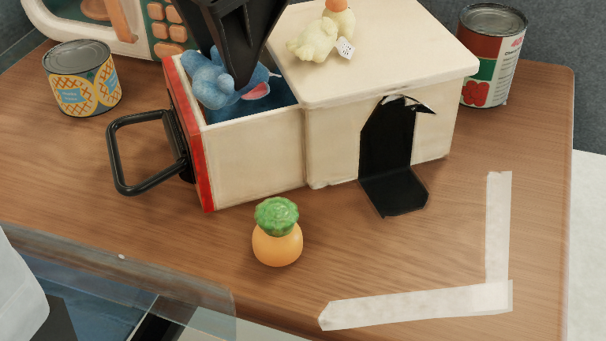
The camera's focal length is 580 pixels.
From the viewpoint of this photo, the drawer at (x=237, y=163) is 452 millimeters away.
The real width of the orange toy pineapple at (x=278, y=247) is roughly 36 millimeters.
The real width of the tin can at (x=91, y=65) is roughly 62 millimeters.
